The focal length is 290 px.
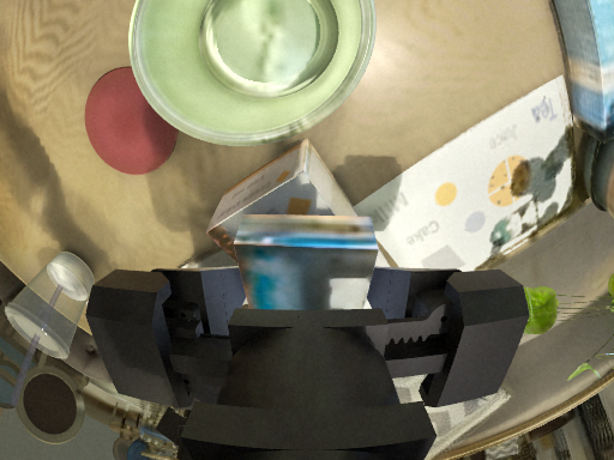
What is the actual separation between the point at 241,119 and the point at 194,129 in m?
0.029

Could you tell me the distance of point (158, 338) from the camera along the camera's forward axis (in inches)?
3.52

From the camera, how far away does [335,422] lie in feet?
0.151

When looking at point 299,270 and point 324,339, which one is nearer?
point 324,339

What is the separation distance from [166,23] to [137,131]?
0.343 feet

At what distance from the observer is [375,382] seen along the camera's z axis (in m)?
0.063

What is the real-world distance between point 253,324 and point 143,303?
4.4 centimetres

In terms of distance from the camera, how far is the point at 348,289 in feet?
0.526

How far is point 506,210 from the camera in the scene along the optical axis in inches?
8.89

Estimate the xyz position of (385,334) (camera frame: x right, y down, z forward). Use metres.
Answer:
(0.024, 0.032, 0.080)

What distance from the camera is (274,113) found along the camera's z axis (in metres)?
0.138

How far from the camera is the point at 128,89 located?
16.1 cm

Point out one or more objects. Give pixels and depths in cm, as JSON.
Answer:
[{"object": "clear cup", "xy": [53, 298], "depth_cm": 20.8}, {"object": "translucent straw", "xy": [32, 347], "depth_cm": 18.1}, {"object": "white printed leaflet", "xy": [477, 216], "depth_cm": 23.0}, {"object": "green plant", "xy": [537, 309], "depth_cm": 19.7}]

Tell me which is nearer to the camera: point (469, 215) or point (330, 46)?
point (330, 46)

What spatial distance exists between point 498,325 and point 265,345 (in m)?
0.084

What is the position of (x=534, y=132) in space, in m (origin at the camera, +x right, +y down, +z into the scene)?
(0.192, -0.083, 0.177)

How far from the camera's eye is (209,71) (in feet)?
0.510

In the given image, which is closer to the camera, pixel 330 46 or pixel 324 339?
pixel 324 339
